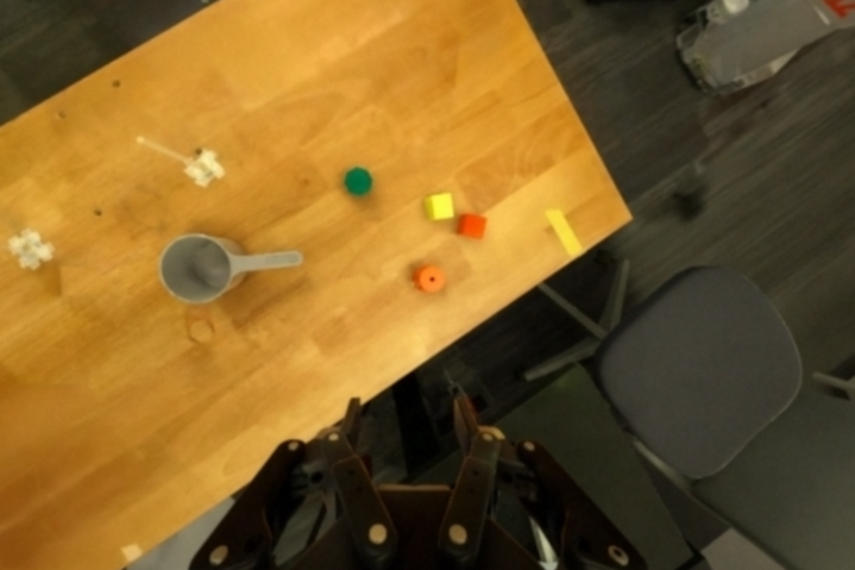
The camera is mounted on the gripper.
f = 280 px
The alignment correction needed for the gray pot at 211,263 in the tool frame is 277 mm to the left and 86 mm up.
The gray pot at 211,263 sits 404 mm from the camera.
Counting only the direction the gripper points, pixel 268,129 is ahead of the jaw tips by 218 mm.
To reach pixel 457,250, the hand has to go right.
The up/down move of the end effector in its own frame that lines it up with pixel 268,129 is 279 mm up.
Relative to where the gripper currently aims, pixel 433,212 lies 45 mm to the right and 160 mm up.
